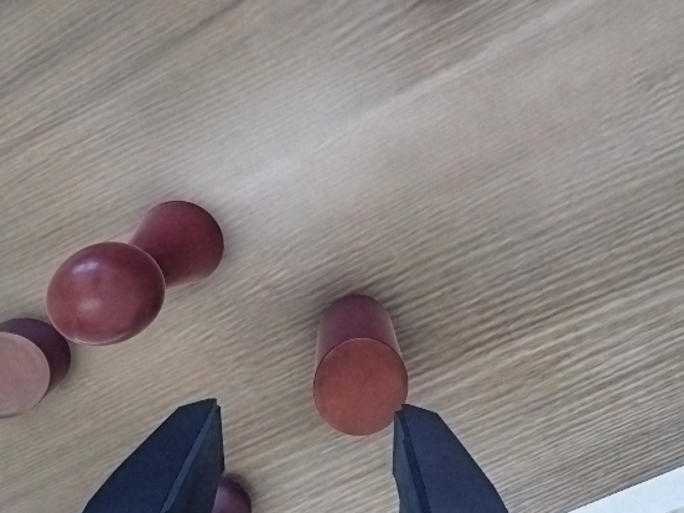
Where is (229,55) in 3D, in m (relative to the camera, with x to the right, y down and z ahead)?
(-0.046, -0.082, 0.150)

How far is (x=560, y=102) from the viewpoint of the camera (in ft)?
0.52

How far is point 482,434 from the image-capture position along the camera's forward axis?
0.21m

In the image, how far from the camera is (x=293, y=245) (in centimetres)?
17.5

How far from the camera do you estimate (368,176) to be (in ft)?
0.55

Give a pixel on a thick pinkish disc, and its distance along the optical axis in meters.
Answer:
(19, 363), 0.175 meters

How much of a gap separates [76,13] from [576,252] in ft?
0.77

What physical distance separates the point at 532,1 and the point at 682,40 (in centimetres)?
6.4

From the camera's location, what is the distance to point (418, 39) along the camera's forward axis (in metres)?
0.15

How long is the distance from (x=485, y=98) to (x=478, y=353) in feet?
0.39

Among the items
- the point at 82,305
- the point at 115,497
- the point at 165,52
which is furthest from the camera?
the point at 165,52

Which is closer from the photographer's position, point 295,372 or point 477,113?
point 477,113

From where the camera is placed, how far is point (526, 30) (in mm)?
150

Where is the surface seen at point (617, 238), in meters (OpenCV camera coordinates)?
(0.124, -0.009, 0.177)

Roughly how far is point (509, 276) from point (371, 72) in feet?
0.36

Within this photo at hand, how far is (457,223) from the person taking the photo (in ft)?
0.57

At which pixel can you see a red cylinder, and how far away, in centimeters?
(351, 350), 14.6 centimeters

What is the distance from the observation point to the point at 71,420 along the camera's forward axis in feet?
0.66

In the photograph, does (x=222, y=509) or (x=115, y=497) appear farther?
(x=222, y=509)
